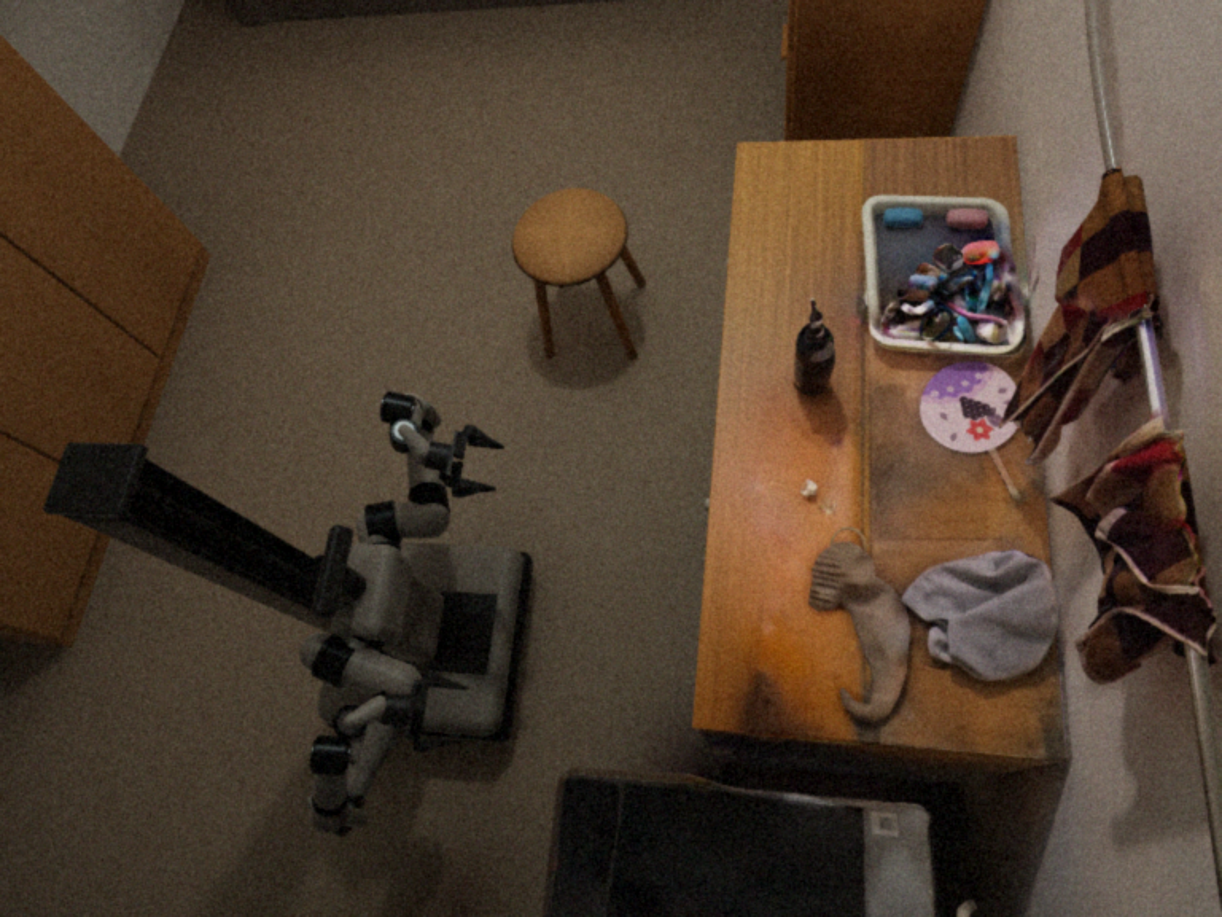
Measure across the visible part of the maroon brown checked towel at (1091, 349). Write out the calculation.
Actual size ≈ 33.7 cm
Endpoints: (1056, 448), (1145, 201)
Size in the image = √((1145 - 1056)² + (448 - 201)²) = 263 px
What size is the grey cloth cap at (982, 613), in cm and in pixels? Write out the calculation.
Actual size ≈ 18.7 cm
Endpoints: (970, 557), (996, 679)
Size in the image = √((996 - 970)² + (679 - 557)²) = 125 px
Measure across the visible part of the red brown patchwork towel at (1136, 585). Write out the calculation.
Actual size ≈ 21.9 cm
Endpoints: (1113, 452), (1149, 658)
Size in the image = √((1149 - 1113)² + (658 - 452)²) = 209 px
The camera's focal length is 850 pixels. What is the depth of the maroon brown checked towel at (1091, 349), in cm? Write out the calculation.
Distance = focal length × actual size / size in the image = 850 × 33.7 / 263 = 108.9 cm
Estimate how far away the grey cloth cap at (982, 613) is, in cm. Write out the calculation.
Distance = focal length × actual size / size in the image = 850 × 18.7 / 125 = 127.2 cm
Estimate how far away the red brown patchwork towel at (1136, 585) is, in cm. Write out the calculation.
Distance = focal length × actual size / size in the image = 850 × 21.9 / 209 = 89.1 cm
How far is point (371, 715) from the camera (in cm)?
147.6
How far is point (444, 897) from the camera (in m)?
2.069
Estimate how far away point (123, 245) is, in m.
2.599
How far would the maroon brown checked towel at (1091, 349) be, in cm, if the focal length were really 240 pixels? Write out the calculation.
Distance = focal length × actual size / size in the image = 240 × 33.7 / 263 = 30.8 cm
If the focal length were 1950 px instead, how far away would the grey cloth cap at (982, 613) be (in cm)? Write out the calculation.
Distance = focal length × actual size / size in the image = 1950 × 18.7 / 125 = 291.7 cm
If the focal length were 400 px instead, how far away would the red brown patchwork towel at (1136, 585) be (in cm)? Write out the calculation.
Distance = focal length × actual size / size in the image = 400 × 21.9 / 209 = 41.9 cm
